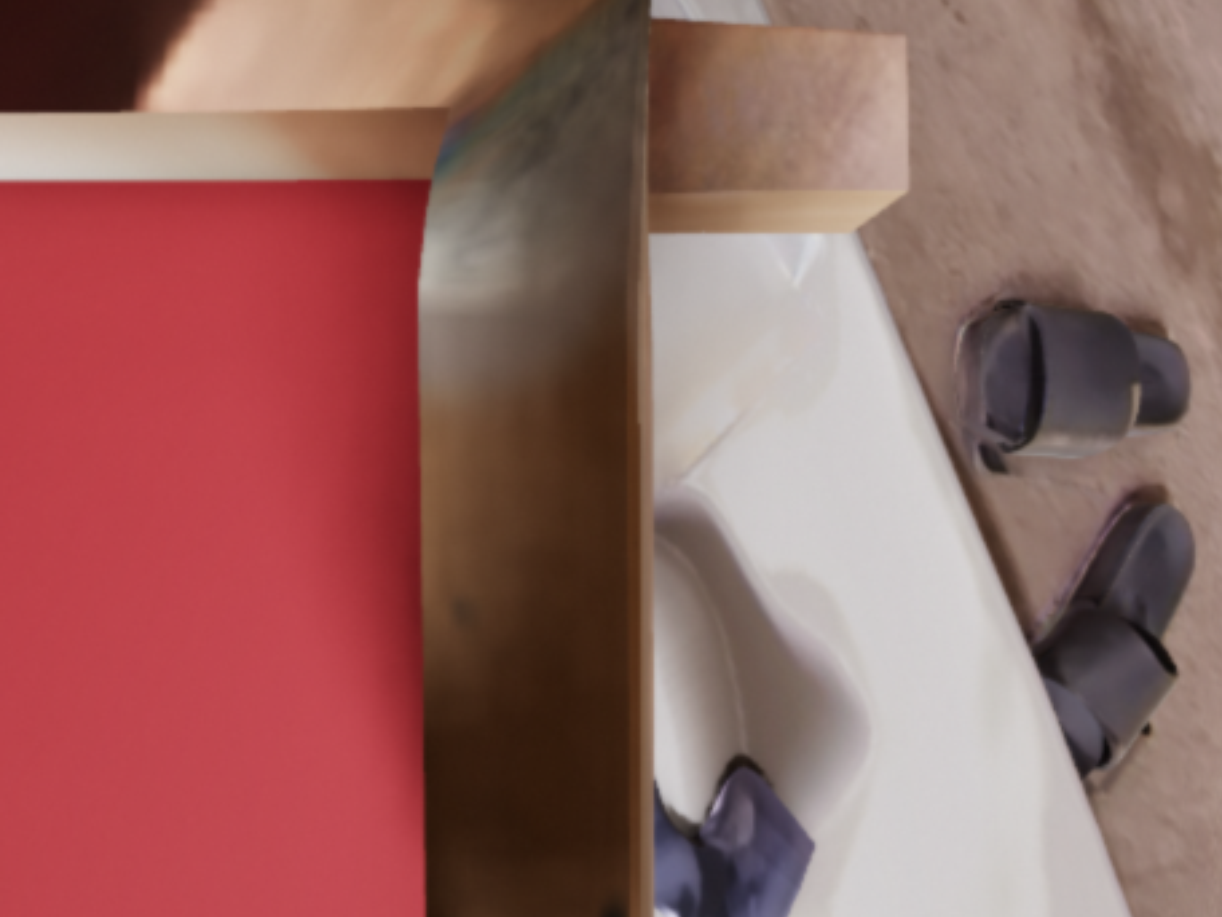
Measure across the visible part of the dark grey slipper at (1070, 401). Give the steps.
Real span ≈ 11.4 cm
Opposite edges: (1063, 457), (1084, 308)
Span in the image = sqrt((1084 - 1063)^2 + (457 - 308)^2) = 150 px
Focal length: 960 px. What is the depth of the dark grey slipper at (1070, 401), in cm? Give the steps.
Distance from the camera = focal length * real span / span in the image = 960 * 11.4 / 150 = 73.0 cm
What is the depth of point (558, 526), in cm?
14.1
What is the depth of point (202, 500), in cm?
19.8
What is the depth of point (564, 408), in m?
0.141
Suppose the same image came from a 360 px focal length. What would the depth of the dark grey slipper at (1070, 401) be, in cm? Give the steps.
Distance from the camera = focal length * real span / span in the image = 360 * 11.4 / 150 = 27.4 cm
